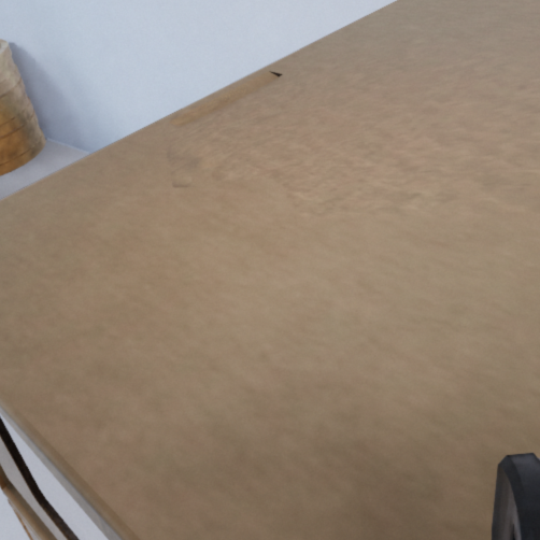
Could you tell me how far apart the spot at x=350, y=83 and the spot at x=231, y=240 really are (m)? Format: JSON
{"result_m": 0.13}

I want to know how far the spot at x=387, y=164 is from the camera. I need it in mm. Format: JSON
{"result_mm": 296}

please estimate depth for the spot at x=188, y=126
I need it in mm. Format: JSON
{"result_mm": 365}

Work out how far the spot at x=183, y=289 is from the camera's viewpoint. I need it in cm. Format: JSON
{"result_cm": 25}

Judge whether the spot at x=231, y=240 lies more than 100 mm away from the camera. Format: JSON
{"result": true}

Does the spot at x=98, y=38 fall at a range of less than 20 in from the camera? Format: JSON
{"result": false}

